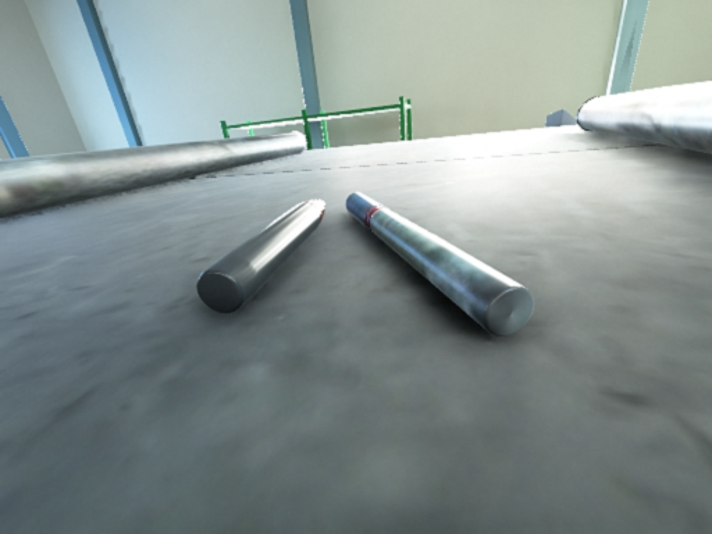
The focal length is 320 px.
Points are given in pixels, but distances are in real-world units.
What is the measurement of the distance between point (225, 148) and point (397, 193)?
0.455 meters

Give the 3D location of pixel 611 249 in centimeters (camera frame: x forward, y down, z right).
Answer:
(11.4, -0.6, 9.1)

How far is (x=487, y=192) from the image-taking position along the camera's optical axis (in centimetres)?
21.6

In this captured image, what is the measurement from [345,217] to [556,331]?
137 millimetres

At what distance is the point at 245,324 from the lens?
0.092 metres

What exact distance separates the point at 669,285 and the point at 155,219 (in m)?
0.294

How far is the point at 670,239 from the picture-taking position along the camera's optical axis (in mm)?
116

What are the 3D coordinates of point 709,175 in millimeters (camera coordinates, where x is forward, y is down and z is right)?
(197, -56, 219)

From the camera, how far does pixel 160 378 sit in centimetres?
7.4

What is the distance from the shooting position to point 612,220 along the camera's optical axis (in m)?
0.141

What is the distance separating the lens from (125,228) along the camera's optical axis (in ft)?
0.741

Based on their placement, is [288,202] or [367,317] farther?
[288,202]

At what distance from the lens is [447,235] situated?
0.145m

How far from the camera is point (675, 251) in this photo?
10.8 cm

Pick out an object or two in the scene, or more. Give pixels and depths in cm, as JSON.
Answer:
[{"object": "dark grey marker", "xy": [241, 278], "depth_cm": 9.4}, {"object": "steel pipe", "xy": [633, 118], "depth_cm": 34.5}]

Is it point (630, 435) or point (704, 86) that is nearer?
point (630, 435)

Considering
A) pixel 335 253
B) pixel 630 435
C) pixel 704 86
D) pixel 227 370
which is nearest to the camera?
pixel 630 435

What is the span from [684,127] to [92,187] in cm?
58.1
